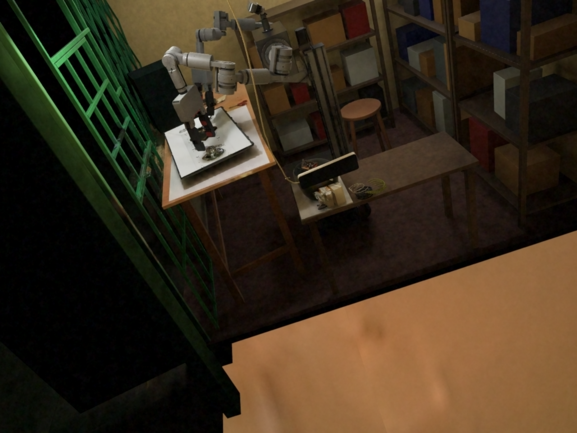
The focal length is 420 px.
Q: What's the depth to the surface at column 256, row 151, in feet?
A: about 7.4 ft
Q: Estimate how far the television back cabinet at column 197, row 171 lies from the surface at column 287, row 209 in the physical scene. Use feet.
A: about 4.6 ft
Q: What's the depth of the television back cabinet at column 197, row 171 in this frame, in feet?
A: about 7.0 ft
